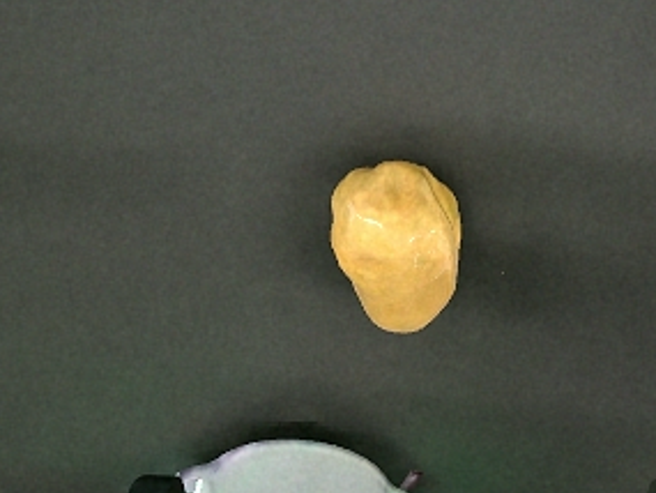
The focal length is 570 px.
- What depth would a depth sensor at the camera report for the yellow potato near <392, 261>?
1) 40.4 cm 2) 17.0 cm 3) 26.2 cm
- 3)
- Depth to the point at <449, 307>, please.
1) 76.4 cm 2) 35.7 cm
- 2)
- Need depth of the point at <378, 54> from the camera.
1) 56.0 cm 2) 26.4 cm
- 2)
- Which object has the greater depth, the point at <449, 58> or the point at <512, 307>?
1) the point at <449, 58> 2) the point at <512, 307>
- 2)
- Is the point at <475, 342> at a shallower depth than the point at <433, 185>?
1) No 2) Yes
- 1)
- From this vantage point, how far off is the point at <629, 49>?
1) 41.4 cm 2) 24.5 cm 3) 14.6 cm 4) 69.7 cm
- 2)
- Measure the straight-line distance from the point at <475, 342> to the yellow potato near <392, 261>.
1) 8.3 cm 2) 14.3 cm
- 2)
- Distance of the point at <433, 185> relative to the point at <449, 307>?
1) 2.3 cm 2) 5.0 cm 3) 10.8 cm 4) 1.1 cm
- 3)
